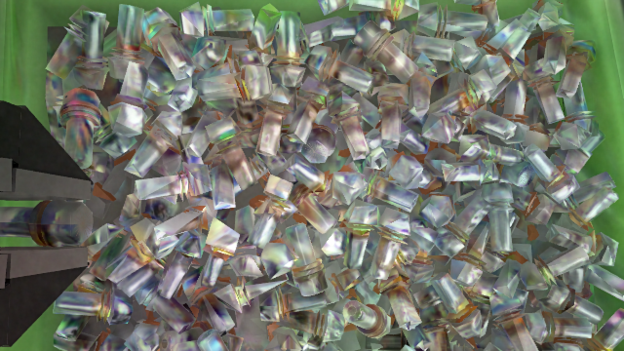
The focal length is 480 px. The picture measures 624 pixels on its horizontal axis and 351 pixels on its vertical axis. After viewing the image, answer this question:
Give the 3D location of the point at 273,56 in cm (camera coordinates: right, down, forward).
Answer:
(-1.8, -5.4, 22.0)

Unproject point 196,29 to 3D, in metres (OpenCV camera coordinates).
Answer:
(-0.048, -0.061, 0.201)

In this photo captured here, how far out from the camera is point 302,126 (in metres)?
0.21

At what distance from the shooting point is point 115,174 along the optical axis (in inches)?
8.53

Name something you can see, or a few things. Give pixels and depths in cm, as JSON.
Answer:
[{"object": "stepped cylinder", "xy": [67, 230], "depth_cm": 14.5}]

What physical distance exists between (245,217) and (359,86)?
0.08 meters

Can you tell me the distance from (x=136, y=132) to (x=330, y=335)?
12.2 cm

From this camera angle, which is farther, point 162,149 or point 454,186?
point 454,186

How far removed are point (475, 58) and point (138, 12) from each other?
0.15 m

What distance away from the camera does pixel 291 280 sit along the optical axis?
0.744 feet

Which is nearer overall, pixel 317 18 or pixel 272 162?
pixel 272 162

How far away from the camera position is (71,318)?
20.3cm

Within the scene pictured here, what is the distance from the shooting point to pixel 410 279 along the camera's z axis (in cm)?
23.0

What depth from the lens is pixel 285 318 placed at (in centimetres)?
22.0

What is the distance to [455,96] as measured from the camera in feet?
0.71

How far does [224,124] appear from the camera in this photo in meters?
0.20

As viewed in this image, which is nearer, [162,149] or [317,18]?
[162,149]

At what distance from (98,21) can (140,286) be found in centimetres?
11.2
